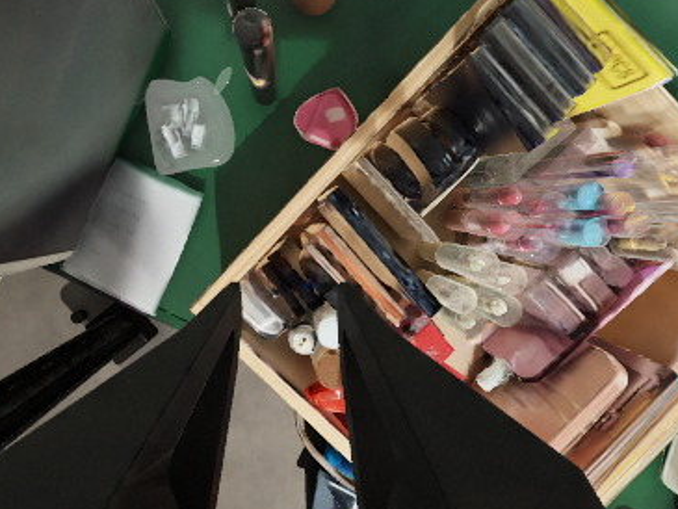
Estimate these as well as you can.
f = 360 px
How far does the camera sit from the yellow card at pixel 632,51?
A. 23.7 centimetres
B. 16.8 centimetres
B
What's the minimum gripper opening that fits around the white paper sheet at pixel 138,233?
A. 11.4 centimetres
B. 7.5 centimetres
B
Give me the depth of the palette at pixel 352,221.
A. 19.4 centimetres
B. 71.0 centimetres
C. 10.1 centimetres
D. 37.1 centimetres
A
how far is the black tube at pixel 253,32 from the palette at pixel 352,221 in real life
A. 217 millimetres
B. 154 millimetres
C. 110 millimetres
C
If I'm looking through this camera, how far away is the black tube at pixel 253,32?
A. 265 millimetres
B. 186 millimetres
B
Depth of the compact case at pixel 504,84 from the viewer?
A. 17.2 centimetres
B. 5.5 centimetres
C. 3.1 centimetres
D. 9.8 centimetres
A
